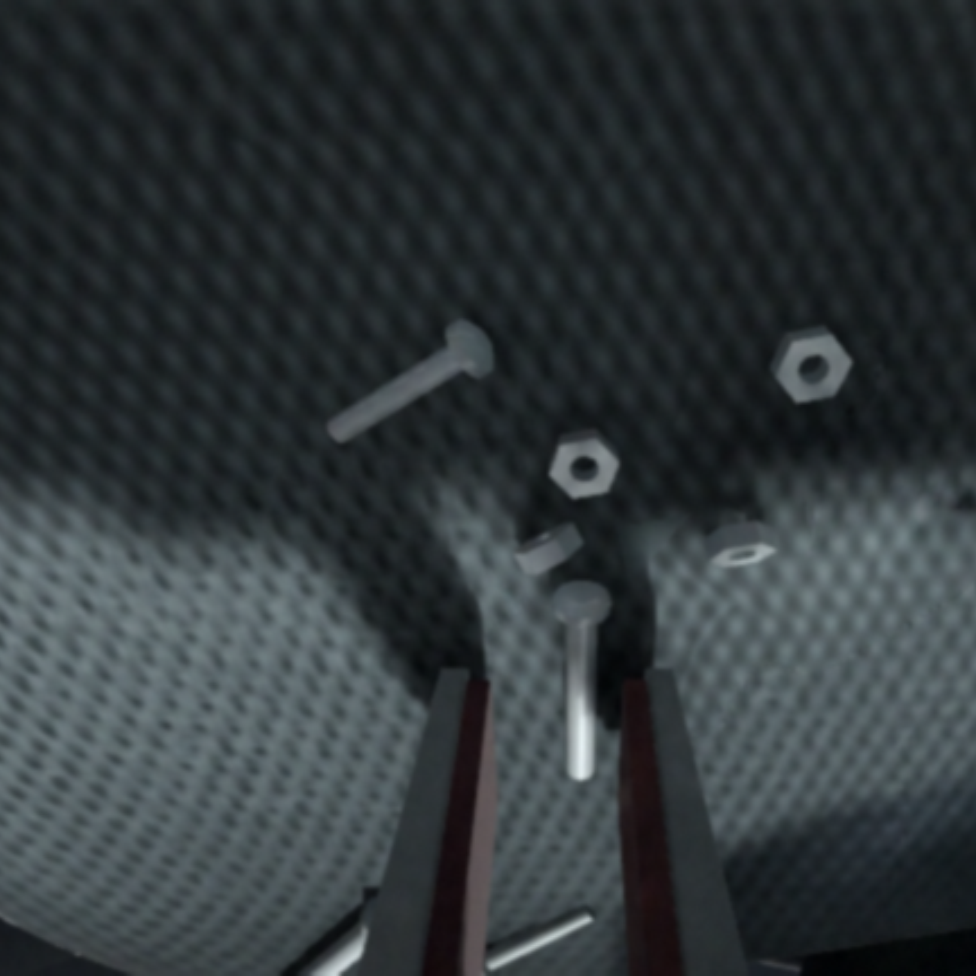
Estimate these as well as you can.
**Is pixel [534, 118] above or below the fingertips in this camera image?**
In the camera image, pixel [534, 118] is above the fingertips.

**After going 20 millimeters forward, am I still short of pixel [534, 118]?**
No.

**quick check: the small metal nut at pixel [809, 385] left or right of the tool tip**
That's right.

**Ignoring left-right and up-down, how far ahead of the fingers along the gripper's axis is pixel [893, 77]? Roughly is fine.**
0.01 meters ahead.

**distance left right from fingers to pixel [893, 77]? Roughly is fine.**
For pixel [893, 77]: 0.03 meters right.

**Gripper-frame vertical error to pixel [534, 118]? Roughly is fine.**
Go 0.08 meters up.

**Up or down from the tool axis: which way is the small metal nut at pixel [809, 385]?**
Move up.

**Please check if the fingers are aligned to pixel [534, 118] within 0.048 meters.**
No.

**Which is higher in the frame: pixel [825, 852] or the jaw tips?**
In the frame, the jaw tips appear higher than pixel [825, 852].

